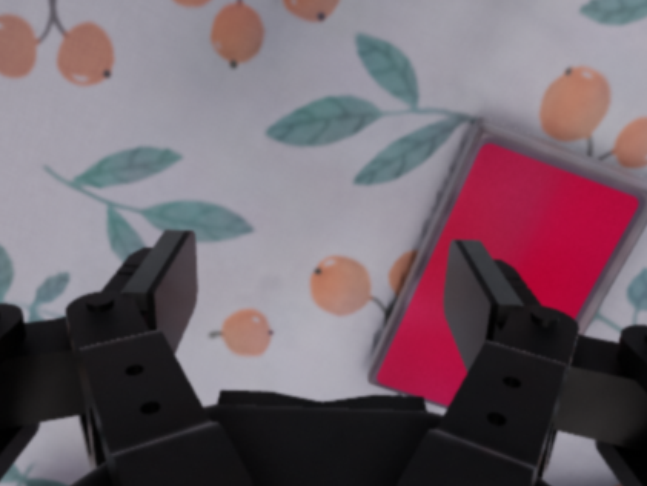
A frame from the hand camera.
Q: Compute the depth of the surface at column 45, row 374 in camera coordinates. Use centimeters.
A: 10.4 centimeters.
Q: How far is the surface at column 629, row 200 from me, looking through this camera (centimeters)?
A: 23.2 centimeters.
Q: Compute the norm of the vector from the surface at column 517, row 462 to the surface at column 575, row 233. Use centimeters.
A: 19.0 centimeters.
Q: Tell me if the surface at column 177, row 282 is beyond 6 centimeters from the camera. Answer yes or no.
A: Yes.
